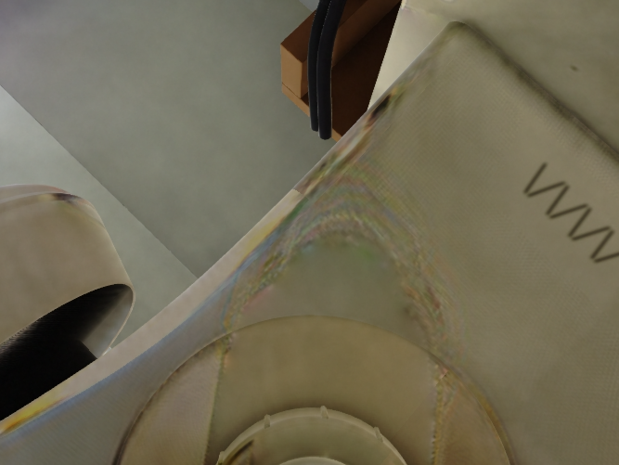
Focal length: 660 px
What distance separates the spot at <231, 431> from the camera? The spot at <231, 431> sits about 123 mm away.
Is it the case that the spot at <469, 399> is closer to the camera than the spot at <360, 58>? yes
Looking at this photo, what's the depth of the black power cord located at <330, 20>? Close to 195 mm.
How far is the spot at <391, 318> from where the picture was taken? The spot at <391, 318> sits about 131 mm away.
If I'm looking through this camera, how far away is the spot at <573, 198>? Its depth is about 138 mm.
